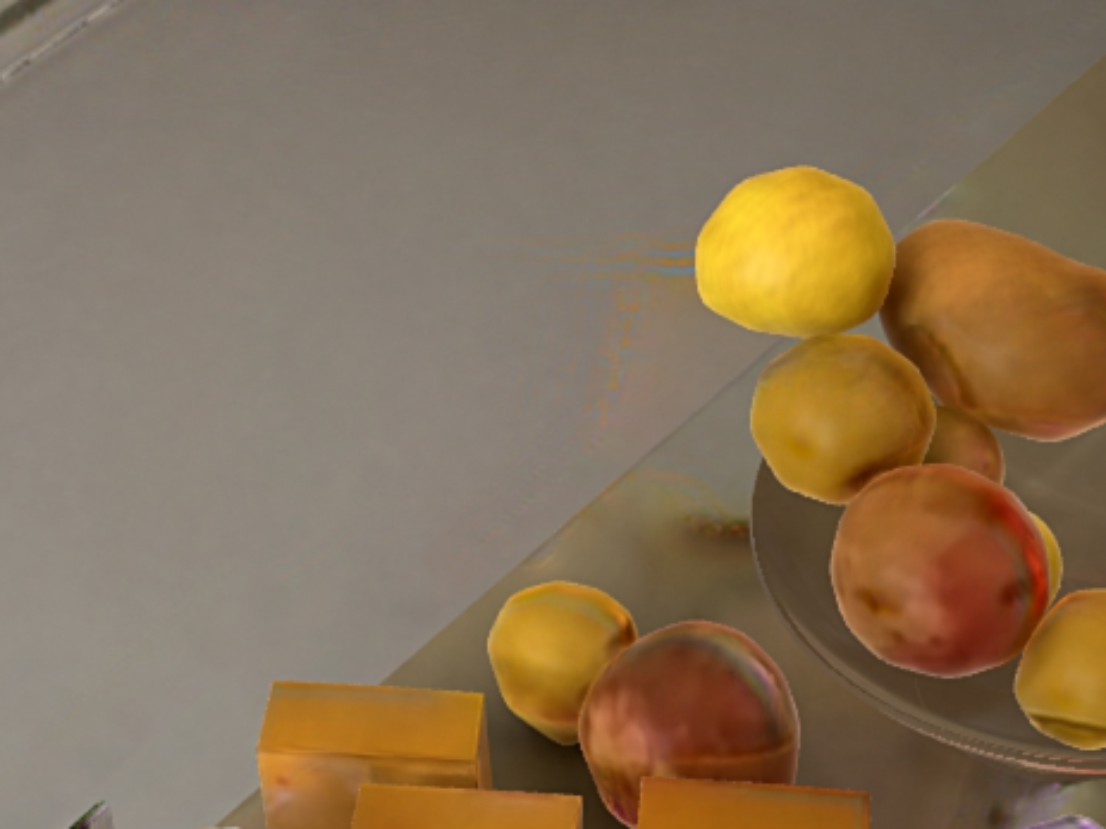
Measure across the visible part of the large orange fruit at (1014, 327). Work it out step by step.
Real span ≈ 8.4 cm
Endpoints: (978, 417), (1047, 248)
Span in pixels = √((1047 − 978)² + (417 − 248)²) = 183 px
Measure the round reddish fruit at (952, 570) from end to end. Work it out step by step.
Real span ≈ 8.9 cm
Endpoints: (831, 570), (1051, 570)
Span in pixels = 1051 − 831 = 220 px
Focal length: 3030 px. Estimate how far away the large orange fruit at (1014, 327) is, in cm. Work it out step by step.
Distance = focal length × real span / span in pixels = 3030 × 8.4 / 183 = 139.1 cm
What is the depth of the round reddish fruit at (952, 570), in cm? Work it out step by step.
Distance = focal length × real span / span in pixels = 3030 × 8.9 / 220 = 122.6 cm
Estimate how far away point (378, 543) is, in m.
2.134
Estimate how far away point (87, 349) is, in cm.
232.0
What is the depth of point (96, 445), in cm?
223.9
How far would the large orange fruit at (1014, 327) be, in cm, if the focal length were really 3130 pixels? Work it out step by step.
Distance = focal length × real span / span in pixels = 3130 × 8.4 / 183 = 143.7 cm
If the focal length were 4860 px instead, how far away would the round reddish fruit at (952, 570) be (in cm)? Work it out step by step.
Distance = focal length × real span / span in pixels = 4860 × 8.9 / 220 = 196.6 cm
